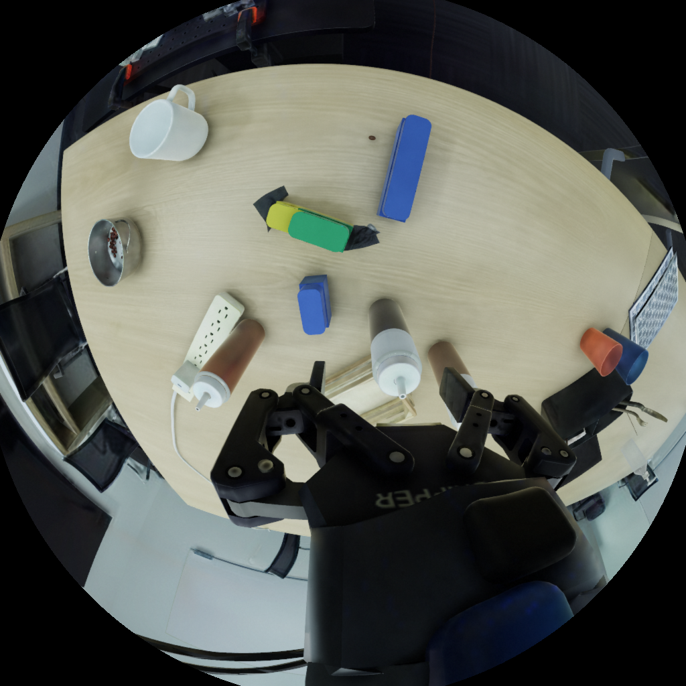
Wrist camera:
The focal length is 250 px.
How far away does the squeeze bottle @ (396,333) sit from the point where this was shot? I need it in millimetres.
245 millimeters
Tell me how far into the scene the white mug @ (184,138) sits, measured from the camera. I need it in millimetres.
179 millimeters
whats closer to the camera the blue toy block @ (317,323) or the green toy block @ (315,225)
the green toy block
What's the depth of the point at (488,441) in this frame? I need it in millimetres.
499 millimeters
